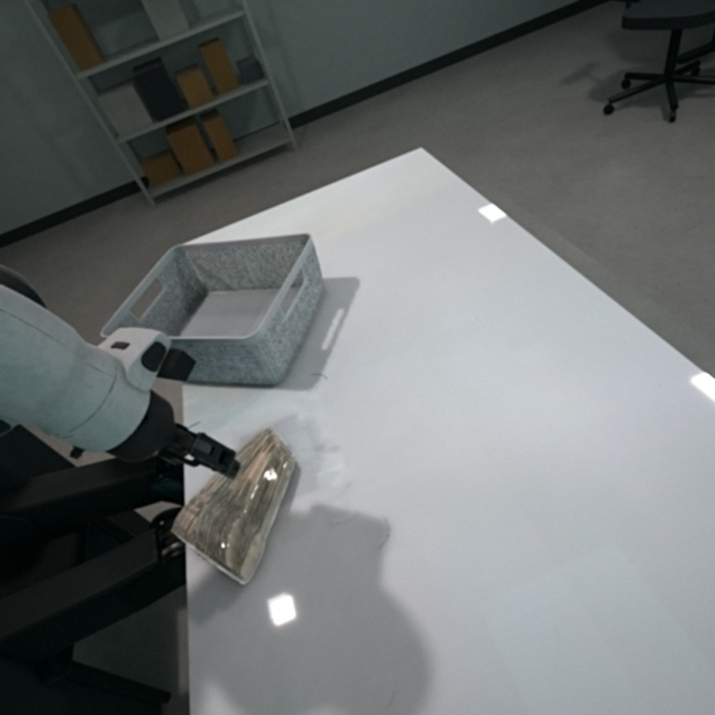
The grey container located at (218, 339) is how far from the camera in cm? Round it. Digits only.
77
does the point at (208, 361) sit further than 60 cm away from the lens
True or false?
true
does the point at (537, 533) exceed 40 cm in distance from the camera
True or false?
true
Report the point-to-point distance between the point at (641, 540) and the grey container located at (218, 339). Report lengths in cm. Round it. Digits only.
64
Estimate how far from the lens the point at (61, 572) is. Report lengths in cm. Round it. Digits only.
106
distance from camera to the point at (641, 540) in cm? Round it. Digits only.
52
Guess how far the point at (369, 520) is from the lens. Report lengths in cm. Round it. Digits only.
62
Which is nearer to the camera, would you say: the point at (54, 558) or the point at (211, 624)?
point at (211, 624)
